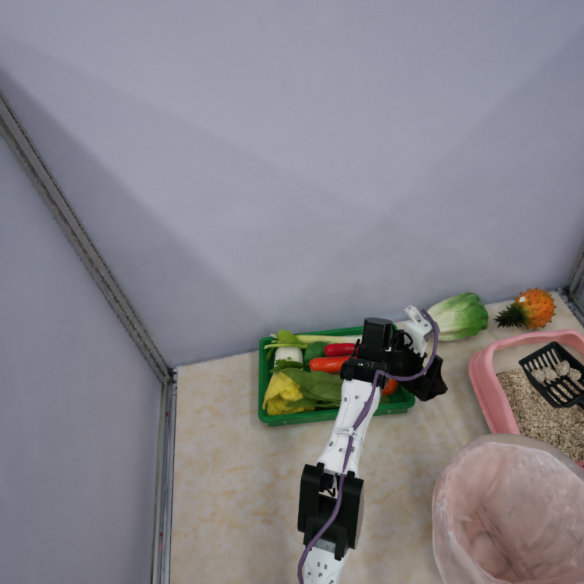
Q1. Need to know how much deeper the spiky orange fruit @ (534, 315) is than the black litter scoop @ (563, 353). Report lengths in mm. Answer in JSON.
A1. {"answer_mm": 278}

Q2. Need to know how much deeper the point at (195, 267) is than the point at (45, 289). Report lengths in mm. Answer in JSON.
A2. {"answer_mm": 274}

Q3. Need to know how much deeper the point at (481, 322) is than the point at (373, 13). Report lengths in mm. Answer in JSON.
A3. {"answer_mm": 446}

